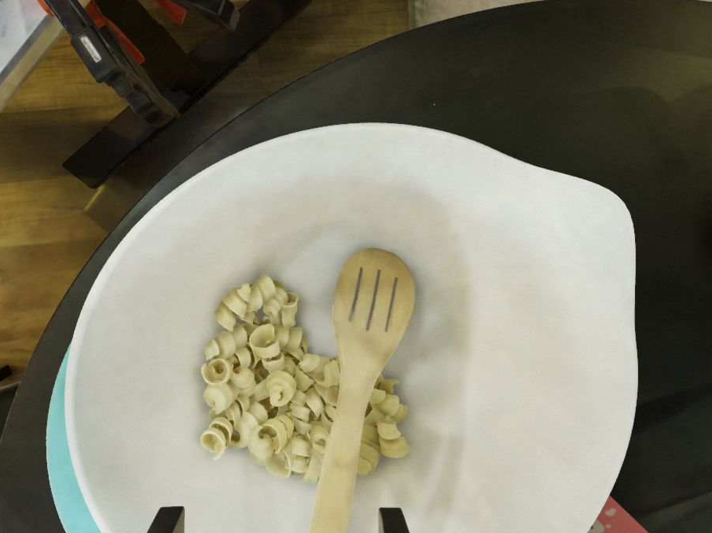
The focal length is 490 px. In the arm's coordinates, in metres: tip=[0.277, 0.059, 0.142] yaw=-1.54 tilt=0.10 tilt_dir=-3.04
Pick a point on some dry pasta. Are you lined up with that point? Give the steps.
Dry pasta: pixel (264, 337)
Going straight down, the gripper lands at: (296, 331)
Offset right in the picture ≈ -0.025 m
Offset up in the picture ≈ -0.002 m
Picture right, in the arm's axes = (cos(yaw), sin(yaw)) = (cos(-1.54), sin(-1.54)) = (0.031, -1.000)
Picture up, in the arm's axes = (-sin(yaw), cos(yaw)) = (1.000, 0.031)
Move = offset right × picture right + offset up × picture up = -0.025 × (0.031, -1.000) + (-0.002) × (1.000, 0.031) = (-0.003, 0.025) m
New position = tip + move = (0.277, 0.059) + (-0.003, 0.025) = (0.274, 0.084) m
Length of the move = √((-0.003)² + 0.025²) = 0.025 m
Lined up (within 0.02 m)? 0.025 ≥ 0.02, so no
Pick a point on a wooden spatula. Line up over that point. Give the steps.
Wooden spatula: pixel (370, 344)
Going straight down, the gripper lands at: (296, 331)
Offset right in the picture ≈ 0.053 m
Offset up in the picture ≈ -0.001 m
Picture right, in the arm's axes = (cos(yaw), sin(yaw)) = (cos(-1.54), sin(-1.54)) = (0.031, -1.000)
Picture up, in the arm's axes = (-sin(yaw), cos(yaw)) = (1.000, 0.031)
Move = offset right × picture right + offset up × picture up = 0.053 × (0.031, -1.000) + (-0.001) × (1.000, 0.031) = (0.001, -0.053) m
New position = tip + move = (0.277, 0.059) + (0.001, -0.053) = (0.278, 0.006) m
Length of the move = √(0.001² + (-0.053)²) = 0.053 m
Lined up before the move (within 0.02 m)? 0.053 ≥ 0.02, so no
